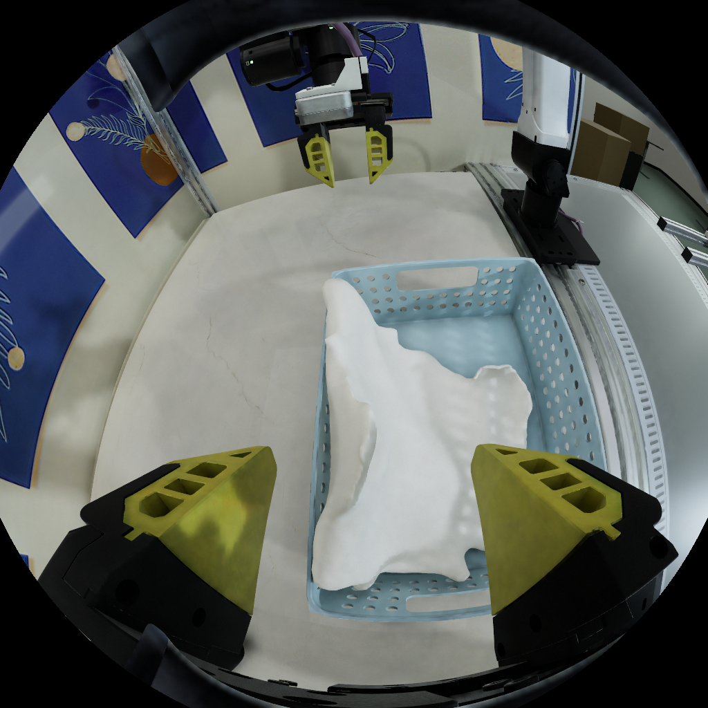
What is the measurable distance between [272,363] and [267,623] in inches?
12.23

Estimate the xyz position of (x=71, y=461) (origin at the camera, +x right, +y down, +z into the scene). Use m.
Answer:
(-0.498, 0.190, 0.255)

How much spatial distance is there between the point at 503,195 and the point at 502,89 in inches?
12.39

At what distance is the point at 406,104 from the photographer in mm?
411

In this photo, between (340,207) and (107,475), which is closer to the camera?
(107,475)

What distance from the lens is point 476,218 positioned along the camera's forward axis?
0.393 meters

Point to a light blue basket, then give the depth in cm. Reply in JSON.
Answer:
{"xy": [442, 338], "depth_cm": 29.0}

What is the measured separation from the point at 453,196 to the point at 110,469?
0.803 meters

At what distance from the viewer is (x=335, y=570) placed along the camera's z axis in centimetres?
12.0

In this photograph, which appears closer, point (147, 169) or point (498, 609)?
point (498, 609)

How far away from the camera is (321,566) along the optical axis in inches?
4.78

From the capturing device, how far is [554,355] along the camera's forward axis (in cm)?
19.7

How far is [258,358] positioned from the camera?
331mm

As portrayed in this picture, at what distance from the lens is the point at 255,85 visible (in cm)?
17.8

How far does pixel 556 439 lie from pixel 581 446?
0.127ft

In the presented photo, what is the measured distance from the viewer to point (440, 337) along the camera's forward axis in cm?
29.1

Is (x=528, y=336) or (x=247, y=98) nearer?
(x=528, y=336)

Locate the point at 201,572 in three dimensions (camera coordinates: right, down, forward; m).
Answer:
(-0.036, 0.052, 0.041)
